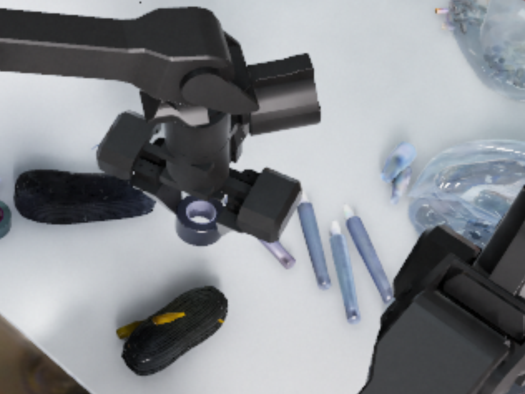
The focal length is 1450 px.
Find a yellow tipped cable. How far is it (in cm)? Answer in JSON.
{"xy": [195, 320], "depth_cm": 137.3}
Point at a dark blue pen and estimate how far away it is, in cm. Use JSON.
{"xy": [319, 266], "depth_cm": 144.2}
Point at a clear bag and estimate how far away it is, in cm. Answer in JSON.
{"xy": [467, 20], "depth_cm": 167.5}
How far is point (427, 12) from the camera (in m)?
1.699
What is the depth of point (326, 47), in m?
1.657
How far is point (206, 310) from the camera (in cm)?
138.0
